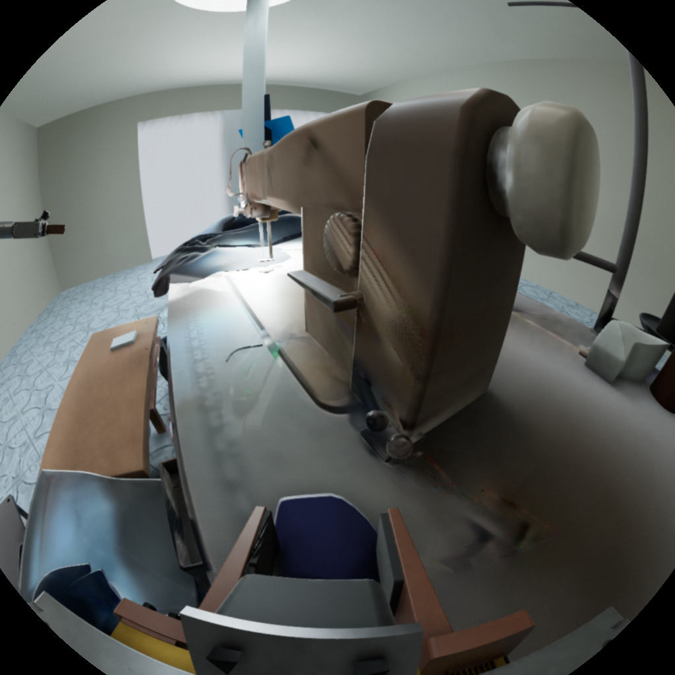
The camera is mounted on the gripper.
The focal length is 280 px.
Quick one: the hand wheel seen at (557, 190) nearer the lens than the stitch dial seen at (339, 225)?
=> Yes.
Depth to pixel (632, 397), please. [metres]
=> About 0.184 m from the camera.
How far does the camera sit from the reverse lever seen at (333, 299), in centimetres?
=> I'd estimate 17.0 cm.
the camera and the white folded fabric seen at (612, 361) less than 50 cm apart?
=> Yes.
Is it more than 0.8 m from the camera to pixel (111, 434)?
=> No.
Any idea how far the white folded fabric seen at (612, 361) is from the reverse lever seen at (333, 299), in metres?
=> ~0.305 m
